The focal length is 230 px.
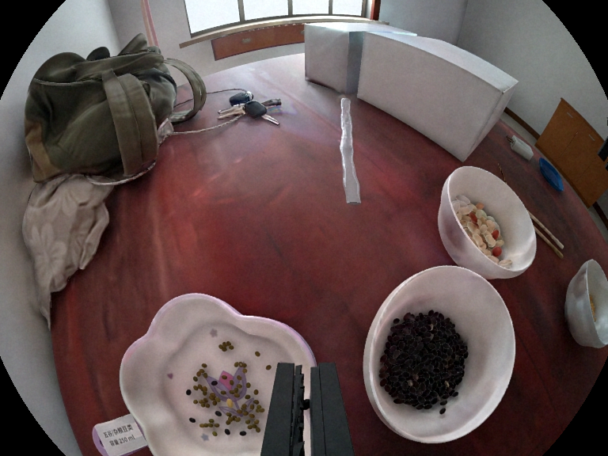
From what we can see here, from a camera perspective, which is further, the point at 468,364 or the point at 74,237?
the point at 74,237

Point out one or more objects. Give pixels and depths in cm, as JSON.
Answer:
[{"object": "translucent plastic strip", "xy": [353, 188], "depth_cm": 23.9}, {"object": "white box", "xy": [442, 72], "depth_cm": 22.0}, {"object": "green backpack", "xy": [115, 106], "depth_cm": 17.3}, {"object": "beige floral cloth", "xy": [55, 249], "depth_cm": 15.7}, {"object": "white bowl", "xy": [487, 211], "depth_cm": 20.7}, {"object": "white plug charger", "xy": [520, 150], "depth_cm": 31.2}]

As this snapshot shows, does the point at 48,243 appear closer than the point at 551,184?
Yes

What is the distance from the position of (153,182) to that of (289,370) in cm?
30.0

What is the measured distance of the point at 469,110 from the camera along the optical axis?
8.80 inches

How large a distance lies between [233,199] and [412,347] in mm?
223

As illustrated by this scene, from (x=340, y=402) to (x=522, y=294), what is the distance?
269 millimetres

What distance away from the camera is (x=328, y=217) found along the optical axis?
22.7cm

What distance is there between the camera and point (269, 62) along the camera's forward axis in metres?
0.51

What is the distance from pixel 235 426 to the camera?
0.12 meters

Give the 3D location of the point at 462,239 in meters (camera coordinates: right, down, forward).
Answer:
(0.126, 0.009, 0.150)

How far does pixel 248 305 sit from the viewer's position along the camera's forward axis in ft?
0.59

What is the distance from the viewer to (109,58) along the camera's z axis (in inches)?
8.20

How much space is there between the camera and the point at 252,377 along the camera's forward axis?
0.474 feet

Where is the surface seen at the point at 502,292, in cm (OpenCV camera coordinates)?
(21.7, 7.1, 17.5)

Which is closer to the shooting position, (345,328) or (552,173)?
(345,328)

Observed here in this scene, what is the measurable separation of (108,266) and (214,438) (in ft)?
0.70

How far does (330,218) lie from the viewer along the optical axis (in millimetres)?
226
